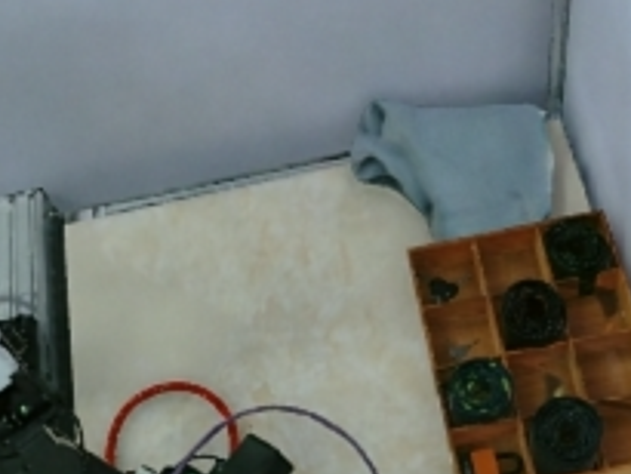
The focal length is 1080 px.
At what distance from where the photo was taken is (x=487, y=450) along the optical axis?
124.5 centimetres

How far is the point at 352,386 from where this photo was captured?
1347mm

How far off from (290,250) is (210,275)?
113mm

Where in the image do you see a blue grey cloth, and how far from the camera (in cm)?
(450, 152), 147.8 cm

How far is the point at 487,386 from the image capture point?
126.5 centimetres

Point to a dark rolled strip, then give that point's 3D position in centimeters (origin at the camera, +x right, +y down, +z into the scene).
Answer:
[567, 238], at (32.0, 0.2, 135.2)

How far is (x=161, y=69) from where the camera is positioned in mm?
1440

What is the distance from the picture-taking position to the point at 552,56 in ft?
4.914

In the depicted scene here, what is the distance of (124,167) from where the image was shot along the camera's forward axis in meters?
1.591

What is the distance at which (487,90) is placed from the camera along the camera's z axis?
1.566m

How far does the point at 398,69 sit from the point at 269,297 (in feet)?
1.184

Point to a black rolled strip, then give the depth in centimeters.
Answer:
(570,420), 119.8 centimeters

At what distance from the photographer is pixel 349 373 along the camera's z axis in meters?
1.357

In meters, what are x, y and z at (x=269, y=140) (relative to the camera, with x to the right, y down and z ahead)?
(-0.065, -0.138, 1.584)

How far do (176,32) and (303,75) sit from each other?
0.609ft

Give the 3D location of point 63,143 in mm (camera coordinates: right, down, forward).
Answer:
(-346, -126, 1530)
